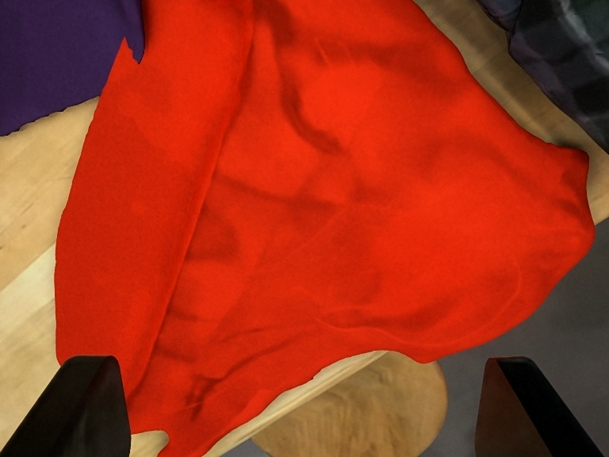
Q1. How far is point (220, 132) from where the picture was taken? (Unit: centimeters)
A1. 27.7cm.

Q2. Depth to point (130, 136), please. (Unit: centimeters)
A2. 29.2cm.

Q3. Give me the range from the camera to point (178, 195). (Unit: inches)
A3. 12.0in.

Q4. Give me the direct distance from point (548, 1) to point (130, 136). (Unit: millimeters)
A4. 223mm.

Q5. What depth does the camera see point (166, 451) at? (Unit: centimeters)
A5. 37.1cm.

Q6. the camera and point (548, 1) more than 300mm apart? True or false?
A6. False.

